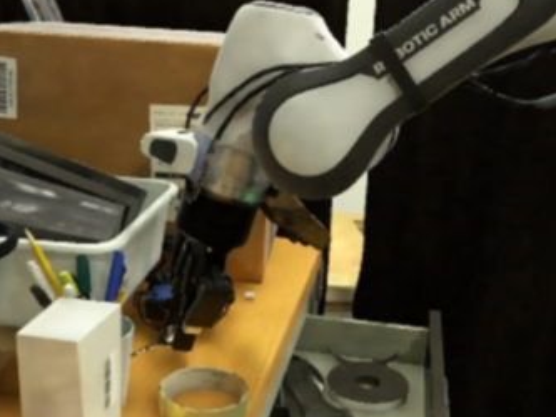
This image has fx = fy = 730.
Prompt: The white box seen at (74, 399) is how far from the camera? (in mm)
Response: 557mm

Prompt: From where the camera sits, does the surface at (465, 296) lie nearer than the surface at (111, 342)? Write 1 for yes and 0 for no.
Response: 0

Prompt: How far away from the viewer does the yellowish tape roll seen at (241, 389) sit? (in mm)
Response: 695mm

